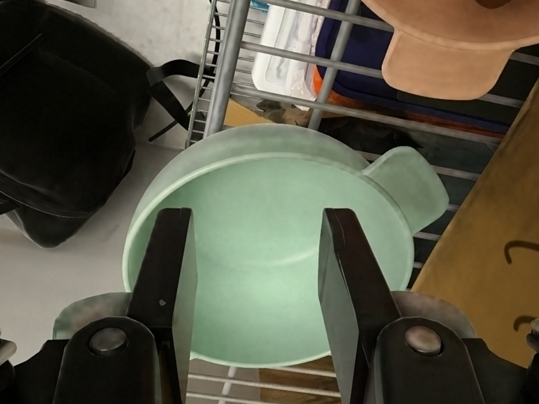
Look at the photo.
Looking down the gripper's axis, the fingertips are behind the surface at column 409, row 222 by 8 cm.
In the gripper's frame, the surface at column 232, row 324 sits relative to its pointing line, up or down, at 12 cm down.
Relative to my fingers, the surface at column 409, row 222 is on my right.
To line up with the surface at column 509, row 202, the gripper must shift right.
For the fingers to line up with the surface at column 232, row 324, the hand should shift 1 cm left.
